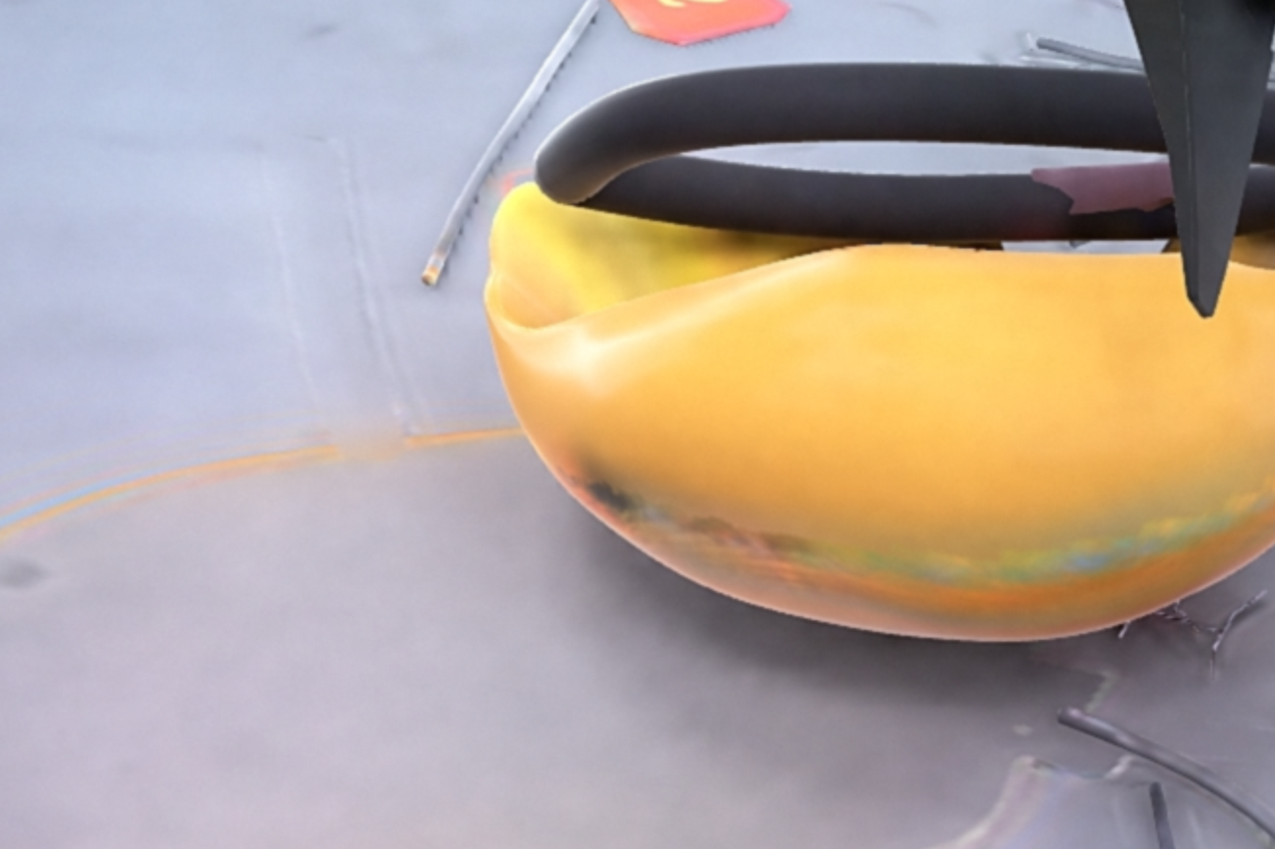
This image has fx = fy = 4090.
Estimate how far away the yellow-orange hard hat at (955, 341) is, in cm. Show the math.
True size ~ 14.4 cm
Edge pixels: (944, 639), (966, 62)
Size in pixels = sqrt((966 - 944)**2 + (639 - 62)**2) = 577 px
Distance = focal length * true size / size in pixels = 4090 * 14.4 / 577 = 102.1 cm
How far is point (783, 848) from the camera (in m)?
1.008
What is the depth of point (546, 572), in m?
1.123
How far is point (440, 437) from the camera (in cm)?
118.8
